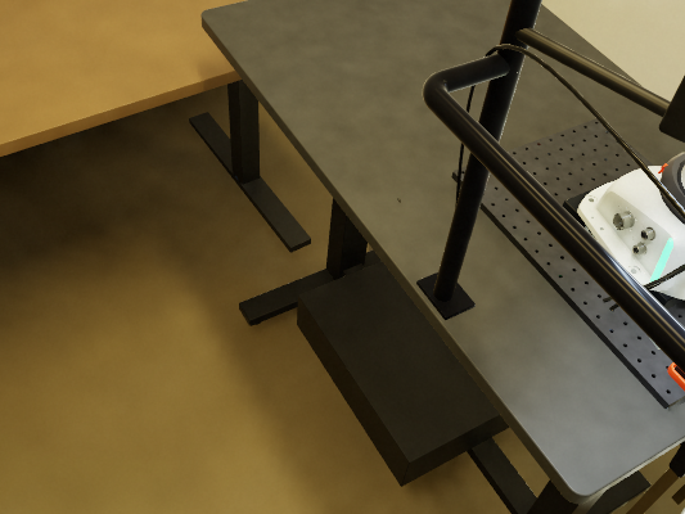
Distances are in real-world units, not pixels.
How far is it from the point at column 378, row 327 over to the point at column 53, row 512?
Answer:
82 cm
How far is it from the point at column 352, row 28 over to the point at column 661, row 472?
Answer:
127 cm
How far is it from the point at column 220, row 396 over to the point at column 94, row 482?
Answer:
34 cm
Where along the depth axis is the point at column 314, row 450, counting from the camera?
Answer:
177 cm
